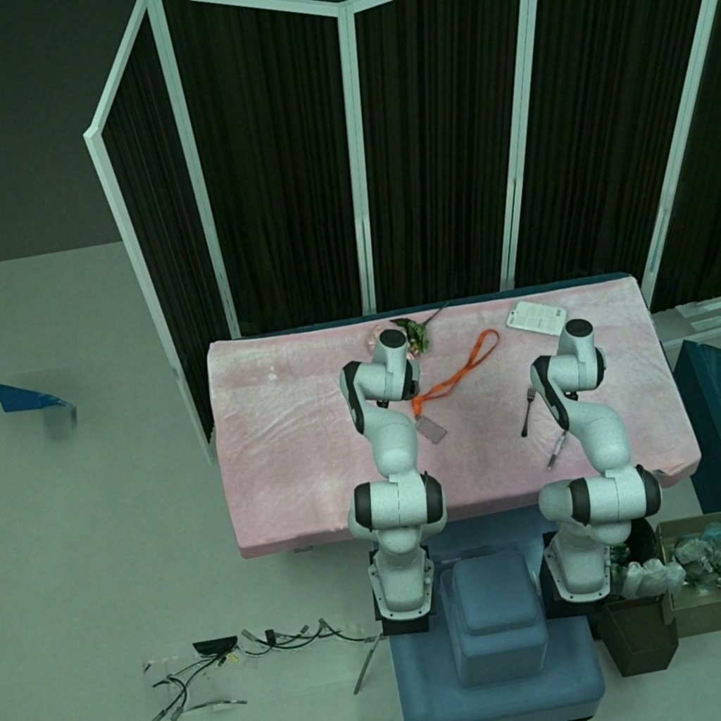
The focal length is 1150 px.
Comparing the orange lanyard at (421, 424) with the point at (612, 436), the object at greater depth is the orange lanyard at (421, 424).
Taking the point at (402, 496) as the reference, the white flat package at (522, 312) is farther away by 1.09 m.
A straight line from the point at (394, 389) to the white flat package at (522, 312) would be 0.94 m long.
The point at (394, 389) lies at roughly 2.91 m from the camera.
From where the picture was taken, the point at (410, 624) is about 3.45 m away.
Measured from the camera, the point at (550, 388) is 2.84 m away.
From the lens, the point at (574, 492) is about 2.63 m away.
The point at (348, 396) is at a depth of 2.88 m.
